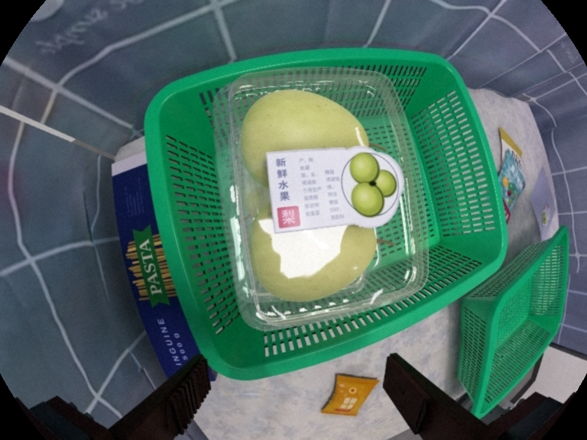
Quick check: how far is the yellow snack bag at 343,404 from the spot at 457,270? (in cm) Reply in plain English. The estimated distance from the spot at 457,270 to the yellow snack bag at 343,404 is 23.4 cm.
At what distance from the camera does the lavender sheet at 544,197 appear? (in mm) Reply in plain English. The depth of the lavender sheet at 544,197 is 321 mm.
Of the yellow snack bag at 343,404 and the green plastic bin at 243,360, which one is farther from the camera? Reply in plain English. Between the green plastic bin at 243,360 and the yellow snack bag at 343,404, the object deeper in the scene is the yellow snack bag.
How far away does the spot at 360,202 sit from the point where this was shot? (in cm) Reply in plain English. Looking through the camera, the spot at 360,202 is about 10.9 cm away.
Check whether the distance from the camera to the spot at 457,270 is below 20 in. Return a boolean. True
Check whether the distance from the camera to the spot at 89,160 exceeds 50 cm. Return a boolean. False
